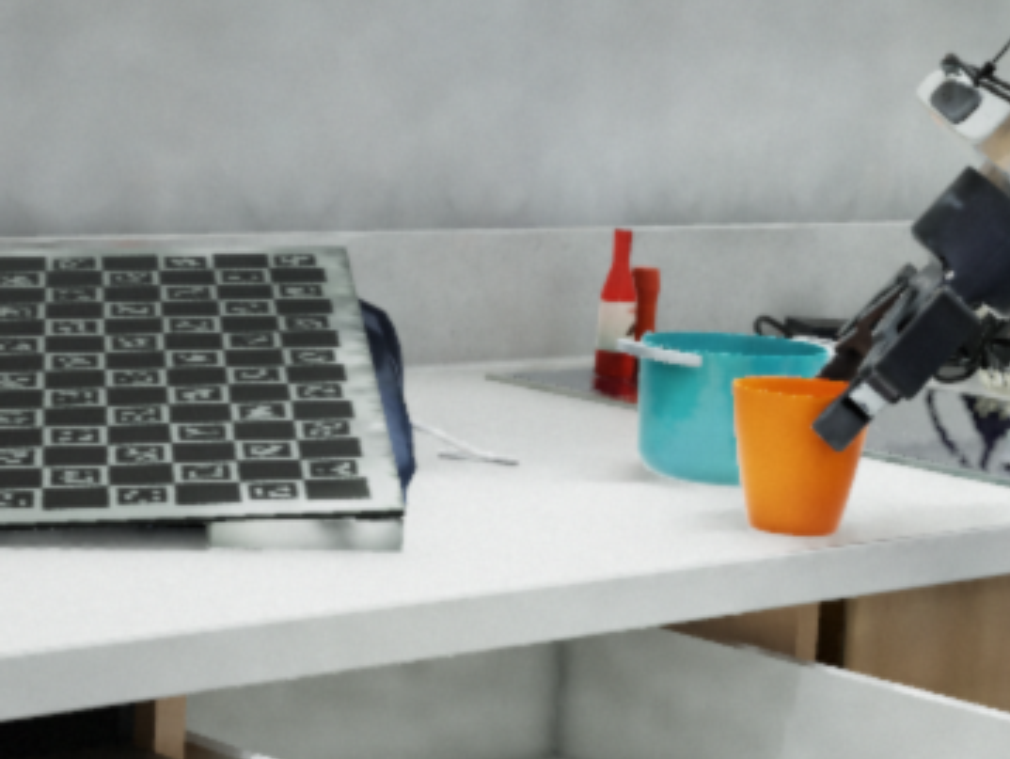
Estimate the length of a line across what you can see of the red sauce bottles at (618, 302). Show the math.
True span ≈ 10.7 cm
Edge pixels: (612, 377), (626, 228)
Span in the image = √((626 - 612)² + (377 - 228)²) = 150 px
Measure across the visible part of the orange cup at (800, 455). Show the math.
True span ≈ 6.7 cm
Edge pixels: (737, 455), (860, 455)
Span in the image = 860 - 737 = 123 px
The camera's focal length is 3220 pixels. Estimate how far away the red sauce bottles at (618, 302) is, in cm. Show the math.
Depth = focal length × true span / span in the image = 3220 × 10.7 / 150 = 229.7 cm
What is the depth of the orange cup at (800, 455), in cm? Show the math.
Depth = focal length × true span / span in the image = 3220 × 6.7 / 123 = 175.4 cm
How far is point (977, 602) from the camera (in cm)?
186.9
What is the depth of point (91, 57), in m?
2.088
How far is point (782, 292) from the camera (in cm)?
259.2
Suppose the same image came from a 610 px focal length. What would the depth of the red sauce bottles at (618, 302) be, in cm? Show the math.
Depth = focal length × true span / span in the image = 610 × 10.7 / 150 = 43.5 cm
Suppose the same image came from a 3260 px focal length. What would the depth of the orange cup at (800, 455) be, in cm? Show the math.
Depth = focal length × true span / span in the image = 3260 × 6.7 / 123 = 177.6 cm
